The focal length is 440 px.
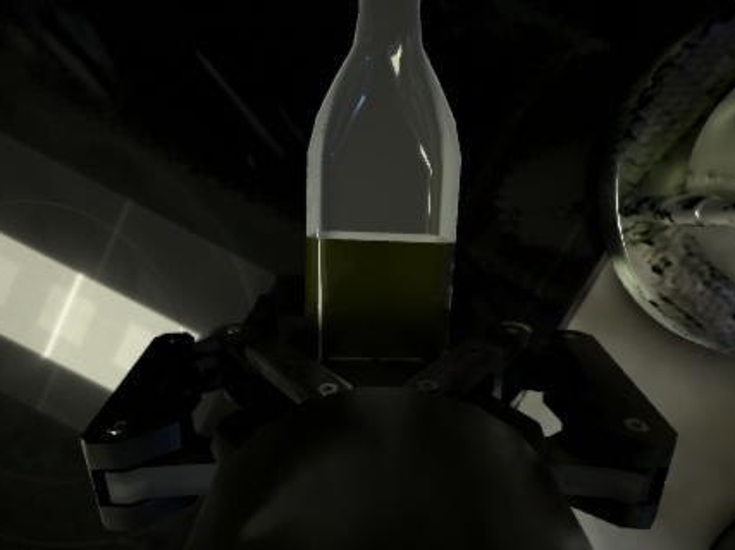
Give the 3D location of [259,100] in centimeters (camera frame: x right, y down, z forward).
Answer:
(-5.2, -8.3, 20.7)

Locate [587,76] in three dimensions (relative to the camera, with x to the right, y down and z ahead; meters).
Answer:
(0.102, -0.092, 0.203)

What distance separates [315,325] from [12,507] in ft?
0.732

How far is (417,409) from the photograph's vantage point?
0.073 m

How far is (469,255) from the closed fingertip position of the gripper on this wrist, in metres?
0.055

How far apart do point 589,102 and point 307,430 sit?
20.5 cm

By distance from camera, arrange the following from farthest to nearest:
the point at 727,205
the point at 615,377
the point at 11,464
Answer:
the point at 11,464, the point at 727,205, the point at 615,377

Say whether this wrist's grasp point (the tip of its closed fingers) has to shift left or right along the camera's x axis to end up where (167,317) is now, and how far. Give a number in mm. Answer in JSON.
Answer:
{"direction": "left", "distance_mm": 104}

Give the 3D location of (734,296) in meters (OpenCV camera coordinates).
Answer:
(0.168, 0.010, 0.202)

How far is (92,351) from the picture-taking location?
0.741 ft

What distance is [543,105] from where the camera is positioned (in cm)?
20.5

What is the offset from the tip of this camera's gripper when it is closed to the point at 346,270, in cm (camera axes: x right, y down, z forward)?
(-0.9, -1.6, -5.5)

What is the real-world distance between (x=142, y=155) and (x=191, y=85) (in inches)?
1.65

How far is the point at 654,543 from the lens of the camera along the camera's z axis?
237 mm

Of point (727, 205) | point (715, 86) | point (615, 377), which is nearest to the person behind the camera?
point (615, 377)

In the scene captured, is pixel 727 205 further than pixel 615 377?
Yes

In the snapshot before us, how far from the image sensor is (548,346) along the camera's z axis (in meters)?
0.155

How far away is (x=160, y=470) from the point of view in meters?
0.104

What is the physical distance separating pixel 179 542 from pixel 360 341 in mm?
178

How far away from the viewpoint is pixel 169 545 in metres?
0.241

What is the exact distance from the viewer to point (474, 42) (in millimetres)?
202

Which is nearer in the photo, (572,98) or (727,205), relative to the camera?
(727,205)

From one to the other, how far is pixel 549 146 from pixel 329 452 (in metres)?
0.192

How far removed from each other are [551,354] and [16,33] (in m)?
0.275

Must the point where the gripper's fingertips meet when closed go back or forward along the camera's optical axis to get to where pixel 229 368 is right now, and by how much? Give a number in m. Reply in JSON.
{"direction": "back", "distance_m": 0.062}

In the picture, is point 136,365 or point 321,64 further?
point 321,64

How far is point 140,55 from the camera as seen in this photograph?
0.204 meters
